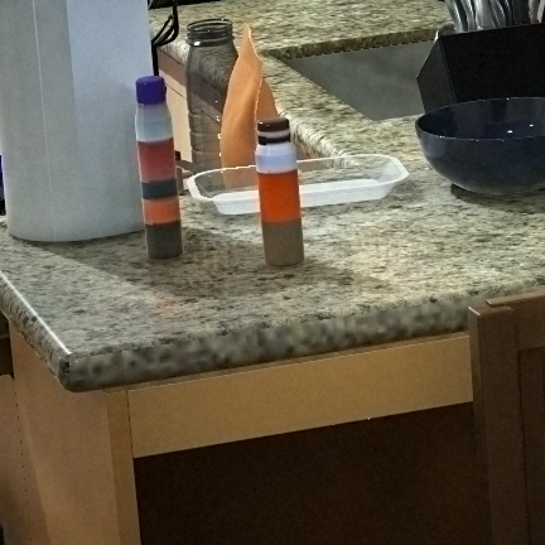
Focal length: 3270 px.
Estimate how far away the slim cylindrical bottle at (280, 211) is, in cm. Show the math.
Real size: about 14.3 cm
Endpoints: (272, 117), (285, 266)
Size in the image = sqrt((285 - 272)^2 + (266 - 117)^2) = 150 px
Distance = focal length * real size / size in the image = 3270 * 14.3 / 150 = 311.7 cm
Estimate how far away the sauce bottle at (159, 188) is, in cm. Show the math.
Real size: about 17.9 cm
Endpoints: (149, 75), (166, 258)
Size in the image = sqrt((166 - 149)^2 + (258 - 75)^2) = 184 px
Distance = focal length * real size / size in the image = 3270 * 17.9 / 184 = 318.1 cm
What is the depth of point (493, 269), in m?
3.068
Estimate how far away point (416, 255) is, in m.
3.131
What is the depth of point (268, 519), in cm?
345.1
